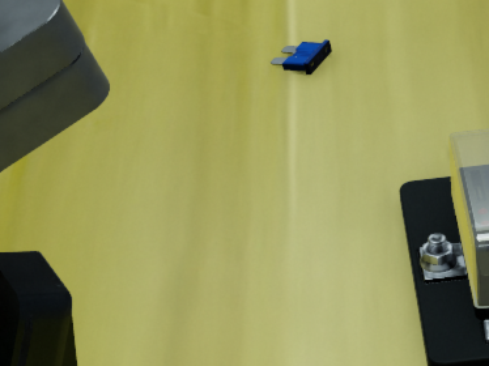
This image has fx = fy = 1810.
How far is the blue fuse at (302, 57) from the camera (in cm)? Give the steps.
Physical span: about 2.3 cm
Edges: (270, 62), (327, 55)
Span in the image = sqrt((327 - 270)^2 + (62 - 55)^2) = 57 px
Distance from the camera = focal length * physical span / span in the image = 1810 * 2.3 / 57 = 73.0 cm
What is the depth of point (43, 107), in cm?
34.7
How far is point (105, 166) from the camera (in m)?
0.667
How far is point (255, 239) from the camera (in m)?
0.624
